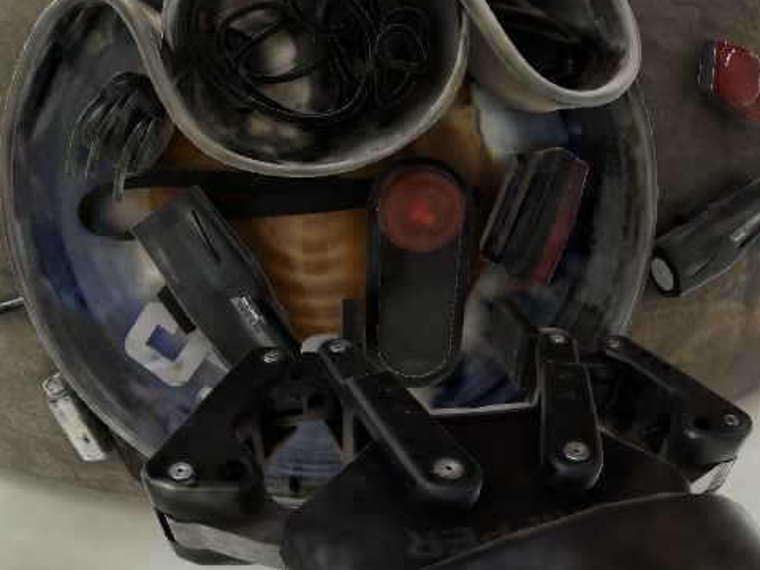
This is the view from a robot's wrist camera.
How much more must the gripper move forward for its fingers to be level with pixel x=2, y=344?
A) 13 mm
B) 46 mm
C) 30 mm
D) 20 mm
C
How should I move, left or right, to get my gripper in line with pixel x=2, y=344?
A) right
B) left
B
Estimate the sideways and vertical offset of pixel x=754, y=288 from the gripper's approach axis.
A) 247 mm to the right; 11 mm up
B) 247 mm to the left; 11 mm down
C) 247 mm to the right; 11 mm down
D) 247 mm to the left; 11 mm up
C
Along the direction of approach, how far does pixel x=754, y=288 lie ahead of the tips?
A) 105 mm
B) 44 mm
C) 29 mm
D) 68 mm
C
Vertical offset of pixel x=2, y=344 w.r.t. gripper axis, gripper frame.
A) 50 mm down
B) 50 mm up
A
